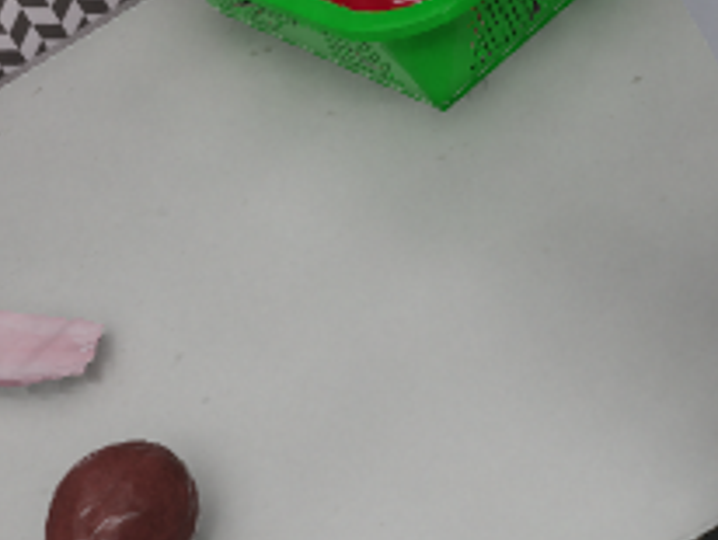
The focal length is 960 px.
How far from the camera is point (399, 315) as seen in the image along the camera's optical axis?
1.841 feet

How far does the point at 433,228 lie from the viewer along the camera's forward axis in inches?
23.50

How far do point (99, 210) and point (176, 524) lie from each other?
1.061 feet

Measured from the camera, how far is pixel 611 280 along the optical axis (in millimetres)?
535

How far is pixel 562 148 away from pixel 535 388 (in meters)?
0.172

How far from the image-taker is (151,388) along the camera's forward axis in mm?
581

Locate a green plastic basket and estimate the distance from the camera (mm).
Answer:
(419,47), 606 mm

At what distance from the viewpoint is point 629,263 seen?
53.9cm

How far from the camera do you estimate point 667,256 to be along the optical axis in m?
0.535

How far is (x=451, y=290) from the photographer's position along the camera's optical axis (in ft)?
1.842

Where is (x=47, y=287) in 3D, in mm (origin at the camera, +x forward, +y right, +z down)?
(674, -228, 13)

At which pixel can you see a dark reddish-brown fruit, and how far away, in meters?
(95, 524), 0.442 meters

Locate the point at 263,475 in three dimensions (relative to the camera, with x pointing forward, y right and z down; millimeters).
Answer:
(518, -53, 110)

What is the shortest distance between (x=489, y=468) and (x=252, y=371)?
153 millimetres

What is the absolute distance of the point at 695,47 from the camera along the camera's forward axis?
0.629 m
